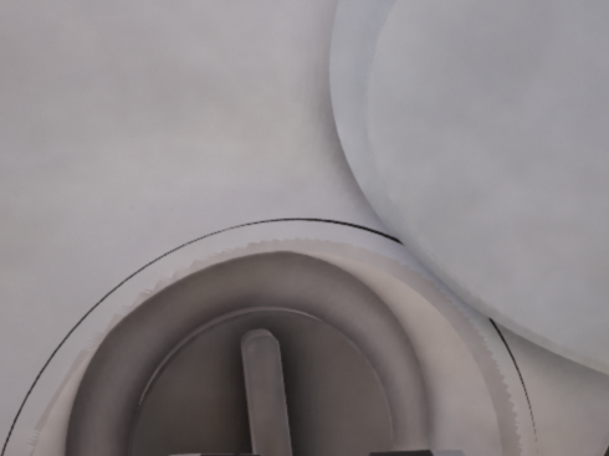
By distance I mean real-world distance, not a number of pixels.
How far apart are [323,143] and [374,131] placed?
0.073ft

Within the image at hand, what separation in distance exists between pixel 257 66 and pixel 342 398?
0.085 meters

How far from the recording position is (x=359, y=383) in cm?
13.4

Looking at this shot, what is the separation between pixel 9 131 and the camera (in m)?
0.091

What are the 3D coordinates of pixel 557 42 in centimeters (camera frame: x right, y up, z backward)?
(3.0, 2.2, -5.9)

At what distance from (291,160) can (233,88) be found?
1.9cm

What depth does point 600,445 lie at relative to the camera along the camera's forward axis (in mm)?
122

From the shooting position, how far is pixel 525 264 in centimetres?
9.1

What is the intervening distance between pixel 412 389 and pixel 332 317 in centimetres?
3.1

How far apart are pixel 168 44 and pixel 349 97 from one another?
0.132 feet

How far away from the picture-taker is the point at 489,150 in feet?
0.250

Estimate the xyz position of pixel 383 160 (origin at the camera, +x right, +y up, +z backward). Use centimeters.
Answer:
(1.4, 1.2, -9.0)

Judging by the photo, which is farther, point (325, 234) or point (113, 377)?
point (113, 377)

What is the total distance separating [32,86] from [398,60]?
0.223 ft

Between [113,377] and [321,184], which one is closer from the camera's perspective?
[321,184]

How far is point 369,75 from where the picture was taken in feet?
0.253

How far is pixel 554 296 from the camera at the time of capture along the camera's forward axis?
0.093 m

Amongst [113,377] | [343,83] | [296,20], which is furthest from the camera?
[113,377]

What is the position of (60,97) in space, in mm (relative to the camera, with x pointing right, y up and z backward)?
(-46, 25, -94)

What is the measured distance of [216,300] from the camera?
0.136 metres

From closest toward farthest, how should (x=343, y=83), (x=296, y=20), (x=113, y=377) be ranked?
(x=343, y=83) → (x=296, y=20) → (x=113, y=377)

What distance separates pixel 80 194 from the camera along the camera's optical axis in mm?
94

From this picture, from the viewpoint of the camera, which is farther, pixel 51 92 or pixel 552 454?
pixel 552 454
